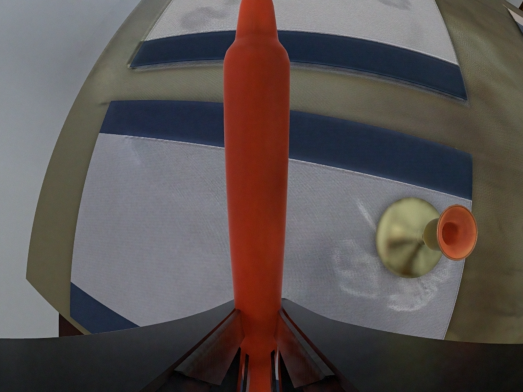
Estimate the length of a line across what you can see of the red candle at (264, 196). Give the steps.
Actual size: about 1.1 cm
Edges: (226, 196), (286, 196)
Size in the image = 286 - 226 = 60 px
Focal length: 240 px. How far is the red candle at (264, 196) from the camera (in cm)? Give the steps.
Distance from the camera = focal length * actual size / size in the image = 240 * 1.1 / 60 = 4.4 cm
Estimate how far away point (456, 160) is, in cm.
18.4
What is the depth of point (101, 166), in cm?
25.0
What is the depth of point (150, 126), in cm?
24.7
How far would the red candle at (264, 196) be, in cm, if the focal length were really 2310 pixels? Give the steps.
Distance from the camera = focal length * actual size / size in the image = 2310 * 1.1 / 60 = 42.4 cm
